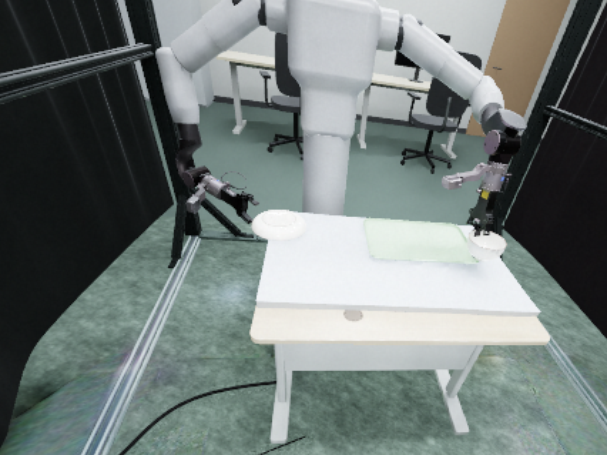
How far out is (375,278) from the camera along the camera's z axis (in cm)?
90.6

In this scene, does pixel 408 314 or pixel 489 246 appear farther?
pixel 489 246

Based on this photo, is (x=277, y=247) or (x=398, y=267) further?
(x=277, y=247)

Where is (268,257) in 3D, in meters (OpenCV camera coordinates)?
(-0.092, 0.096, 0.986)

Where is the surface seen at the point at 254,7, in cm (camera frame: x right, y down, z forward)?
(-10.9, -57.7, 107.7)

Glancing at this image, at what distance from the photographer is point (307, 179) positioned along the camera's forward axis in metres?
1.30

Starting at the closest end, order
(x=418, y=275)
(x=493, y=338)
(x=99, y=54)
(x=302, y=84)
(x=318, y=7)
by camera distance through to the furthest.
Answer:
1. (x=493, y=338)
2. (x=418, y=275)
3. (x=318, y=7)
4. (x=302, y=84)
5. (x=99, y=54)

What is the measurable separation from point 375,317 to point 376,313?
0.02 metres

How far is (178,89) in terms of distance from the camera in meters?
1.18

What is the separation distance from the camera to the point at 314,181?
127.7 centimetres

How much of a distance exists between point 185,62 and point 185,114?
140 mm

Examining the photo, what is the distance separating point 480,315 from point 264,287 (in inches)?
23.67

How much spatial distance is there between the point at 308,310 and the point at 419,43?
2.830ft

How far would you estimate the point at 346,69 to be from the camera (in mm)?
1076

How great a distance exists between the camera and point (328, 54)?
1.06 metres

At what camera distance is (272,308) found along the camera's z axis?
2.709 ft

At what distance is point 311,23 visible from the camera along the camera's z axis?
1.04 meters
